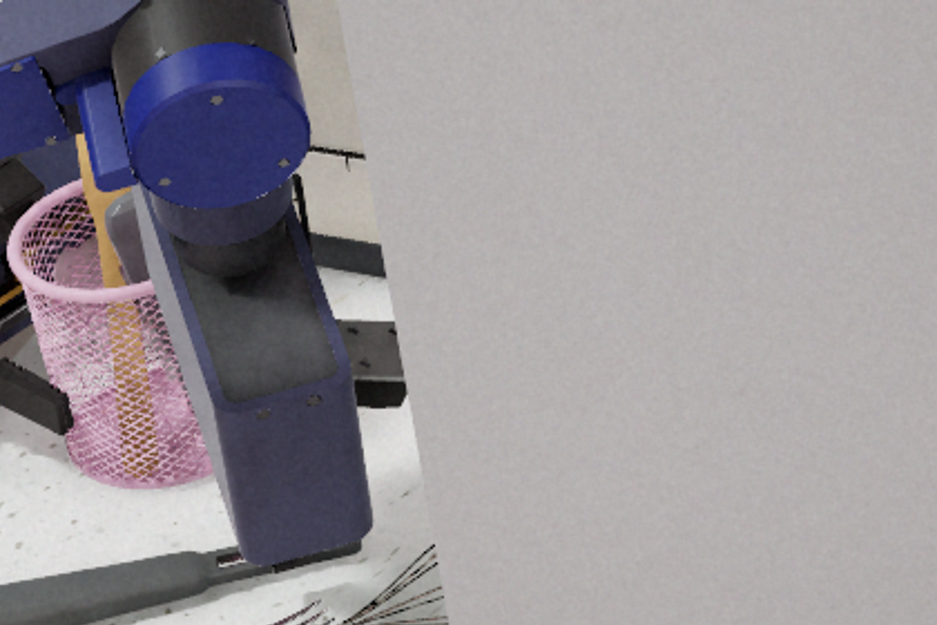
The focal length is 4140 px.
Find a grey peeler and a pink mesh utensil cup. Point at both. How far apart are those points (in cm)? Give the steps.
Grey peeler: pixel (7, 619), depth ≈ 149.1 cm
Pink mesh utensil cup: pixel (99, 449), depth ≈ 156.1 cm
Gap across the image ≈ 6.9 cm
Depth gap = 156.1 - 149.1 = 7.0 cm
Straight-line distance = √(gap across the image² + depth gap²) = √(6.9² + 7.0²) = 9.8 cm
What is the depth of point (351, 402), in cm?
134.1
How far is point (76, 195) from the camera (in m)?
1.57
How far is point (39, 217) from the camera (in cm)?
156.0
